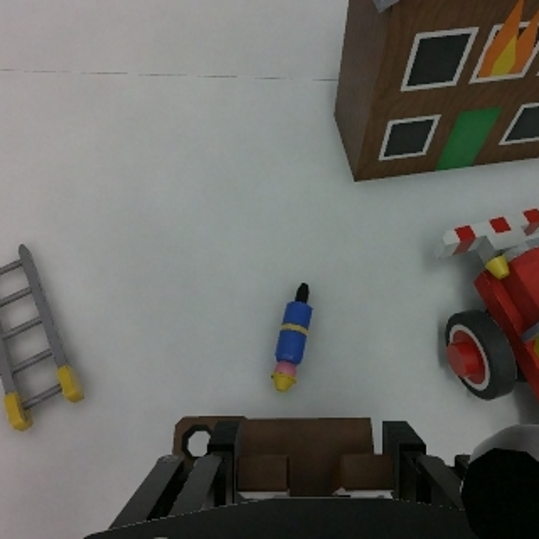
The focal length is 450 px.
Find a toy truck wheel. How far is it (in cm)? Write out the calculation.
Location: (480, 342)
Endpoints: (464, 310), (494, 399)
Span in pixels = sqrt((494 - 464)^2 + (399 - 310)^2) = 94 px
Physical span ≈ 4.7 cm
Depth = focal length * physical span / span in pixels = 450 * 4.7 / 94 = 22.5 cm
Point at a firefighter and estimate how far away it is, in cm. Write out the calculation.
Location: (290, 347)
Endpoints: (281, 392), (303, 283)
Span in pixels = sqrt((303 - 281)^2 + (392 - 283)^2) = 111 px
Physical span ≈ 6.7 cm
Depth = focal length * physical span / span in pixels = 450 * 6.7 / 111 = 27.2 cm
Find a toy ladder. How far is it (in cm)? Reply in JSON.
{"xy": [10, 384], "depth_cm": 25.2}
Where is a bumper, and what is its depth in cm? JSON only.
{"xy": [528, 223], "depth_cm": 26.1}
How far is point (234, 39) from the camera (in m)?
0.413
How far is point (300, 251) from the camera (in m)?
0.304
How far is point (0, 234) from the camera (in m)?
0.312
